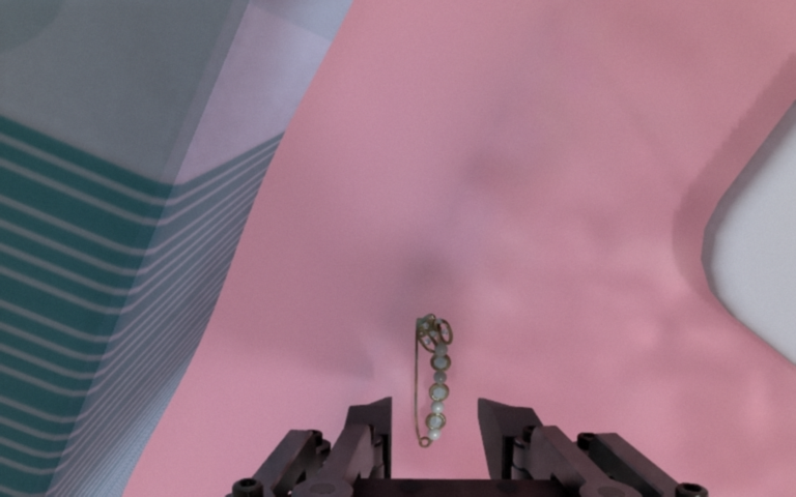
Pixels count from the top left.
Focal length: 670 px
The side-to-side move that centers the gripper on pixel (760, 407) is 12.6 centimetres to the right.
Lining my fingers up with pixel (540, 341) takes a sideways move of 4.1 centimetres to the right.
Depth-wise, along the approach, the pearl pin near (433, 324) lies in front of the fingers by 1.0 centimetres.
Straight-line range from the fingertips to pixel (141, 463): 12.3 centimetres.
